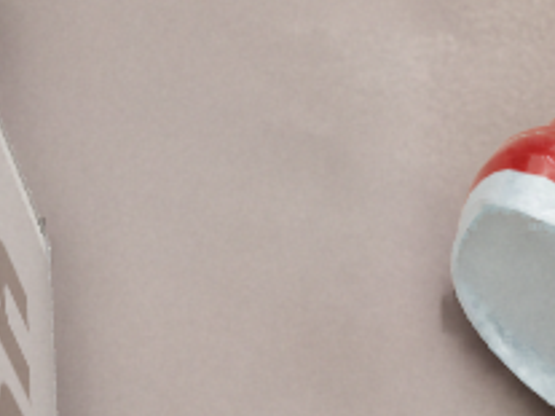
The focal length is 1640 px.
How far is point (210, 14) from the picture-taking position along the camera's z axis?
0.338m

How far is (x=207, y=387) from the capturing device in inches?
11.49

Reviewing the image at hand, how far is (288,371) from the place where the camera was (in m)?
0.296

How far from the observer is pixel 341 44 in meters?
0.338

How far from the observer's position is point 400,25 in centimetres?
34.3

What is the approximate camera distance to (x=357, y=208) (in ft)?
1.039
